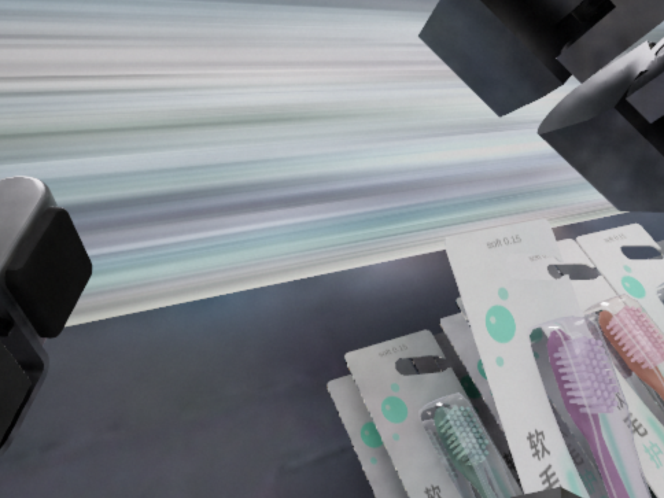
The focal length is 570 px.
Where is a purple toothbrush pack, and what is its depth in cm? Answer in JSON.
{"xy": [538, 340], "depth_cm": 19.3}
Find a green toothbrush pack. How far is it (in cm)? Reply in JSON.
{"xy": [439, 417], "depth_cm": 25.1}
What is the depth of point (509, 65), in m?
0.091
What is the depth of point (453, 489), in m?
0.247
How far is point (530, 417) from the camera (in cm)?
18.7
